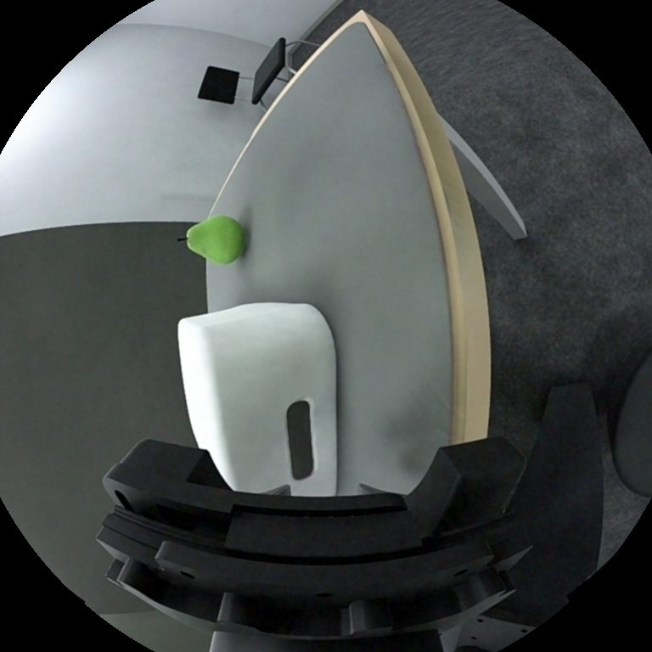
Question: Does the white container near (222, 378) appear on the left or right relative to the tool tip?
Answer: Easy: left.

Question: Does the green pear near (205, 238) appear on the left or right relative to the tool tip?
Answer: Easy: left.

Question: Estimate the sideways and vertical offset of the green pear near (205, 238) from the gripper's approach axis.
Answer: Go 15.2 cm to the left and 17.4 cm up.

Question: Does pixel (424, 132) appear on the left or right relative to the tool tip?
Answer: Easy: right.

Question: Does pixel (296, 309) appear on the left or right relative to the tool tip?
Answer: Easy: left.

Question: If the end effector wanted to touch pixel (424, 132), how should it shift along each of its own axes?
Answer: The TCP reaches pixel (424, 132) after a tool-frame translation of 6.0 cm to the right, 21.5 cm up and 2.7 cm forward.

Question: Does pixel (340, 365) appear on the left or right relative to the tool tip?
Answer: Easy: right.

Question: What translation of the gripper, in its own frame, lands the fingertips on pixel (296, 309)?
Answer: In the gripper frame, the offset from the fingertips to pixel (296, 309) is 2.1 cm to the left, 9.6 cm up and 9.5 cm forward.

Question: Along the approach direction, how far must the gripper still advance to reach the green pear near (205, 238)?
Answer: 20.6 cm along the approach axis.

